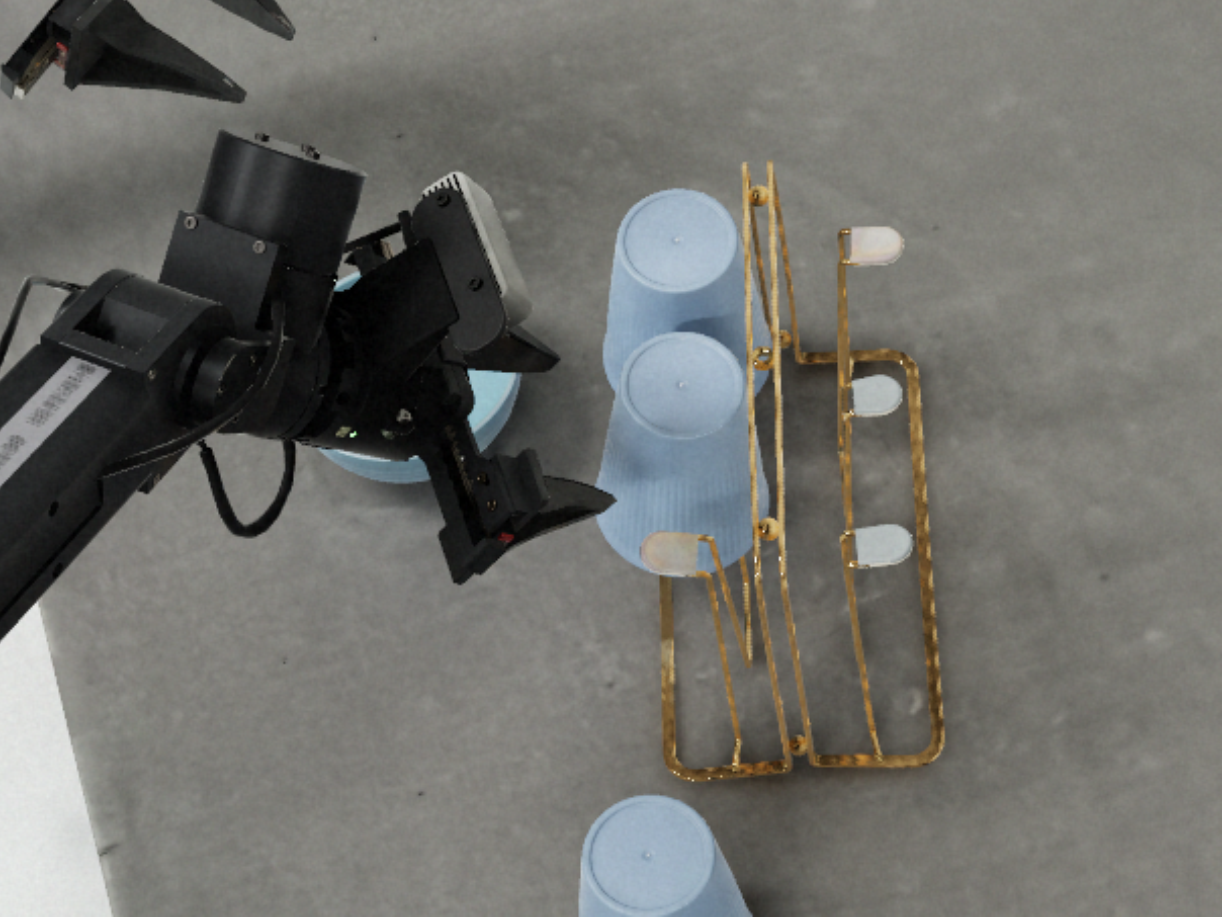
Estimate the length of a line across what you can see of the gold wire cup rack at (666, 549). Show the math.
Actual size ≈ 26.1 cm
Opposite edges: (759, 186), (800, 754)
Apparent size = sqrt((800 - 759)^2 + (754 - 186)^2) = 569 px
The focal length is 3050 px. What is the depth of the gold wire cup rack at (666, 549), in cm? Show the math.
Distance = focal length * actual size / apparent size = 3050 * 26.1 / 569 = 139.9 cm
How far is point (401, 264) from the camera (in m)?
1.23
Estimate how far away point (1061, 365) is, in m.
1.53
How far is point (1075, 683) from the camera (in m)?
1.43
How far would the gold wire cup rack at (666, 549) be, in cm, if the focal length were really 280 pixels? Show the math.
Distance = focal length * actual size / apparent size = 280 * 26.1 / 569 = 12.8 cm
